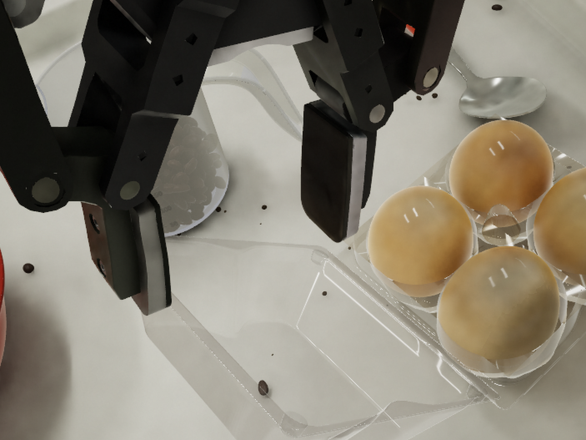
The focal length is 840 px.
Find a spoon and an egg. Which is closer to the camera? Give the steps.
Spoon: at (483, 103), depth ≈ 45.0 cm
Egg: at (503, 321), depth ≈ 30.4 cm
Depths: 30.4 < 45.0
Answer: egg
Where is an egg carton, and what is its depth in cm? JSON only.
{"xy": [299, 368], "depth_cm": 31.5}
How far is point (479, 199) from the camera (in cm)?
35.6
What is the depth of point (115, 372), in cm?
39.7
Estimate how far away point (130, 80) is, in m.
0.179
